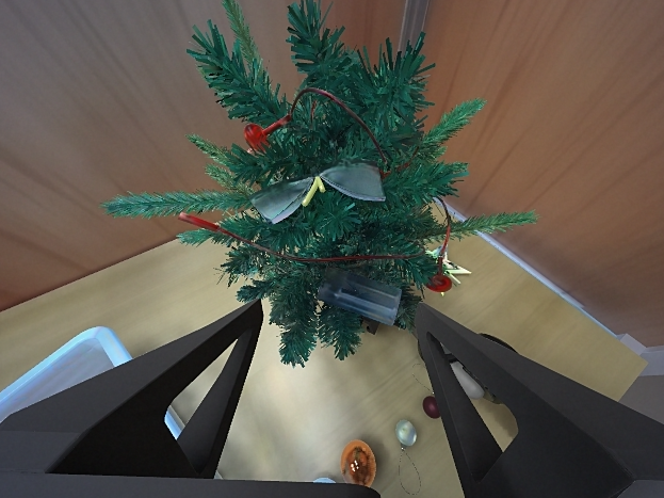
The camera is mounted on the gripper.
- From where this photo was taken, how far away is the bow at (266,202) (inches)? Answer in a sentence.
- The distance between the lens and the bow at (266,202) is 5 inches.
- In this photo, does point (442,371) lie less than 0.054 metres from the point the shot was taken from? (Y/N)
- N
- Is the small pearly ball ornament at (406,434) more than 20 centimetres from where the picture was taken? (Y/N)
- Y
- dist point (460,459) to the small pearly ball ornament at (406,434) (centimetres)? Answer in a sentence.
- The estimated distance from the small pearly ball ornament at (406,434) to point (460,459) is 28 centimetres.
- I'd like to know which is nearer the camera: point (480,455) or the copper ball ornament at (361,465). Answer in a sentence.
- Between point (480,455) and the copper ball ornament at (361,465), the lens is nearest to point (480,455).
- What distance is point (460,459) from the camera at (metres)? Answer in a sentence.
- The range from the camera to point (460,459) is 0.07 metres.
